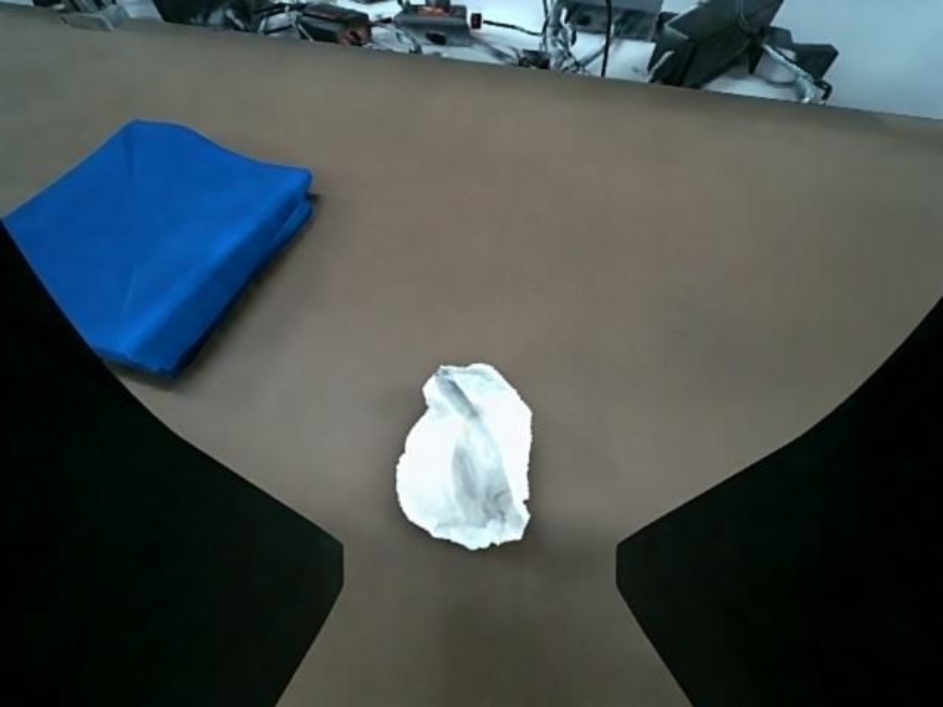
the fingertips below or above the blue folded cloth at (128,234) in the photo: Below
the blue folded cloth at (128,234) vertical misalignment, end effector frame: Up 5.2 inches
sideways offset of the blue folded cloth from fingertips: Left 9.1 inches
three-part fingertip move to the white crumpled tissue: Left 0.4 inches, then up 0.5 inches, then forward 2.9 inches
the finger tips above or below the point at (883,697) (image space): Above
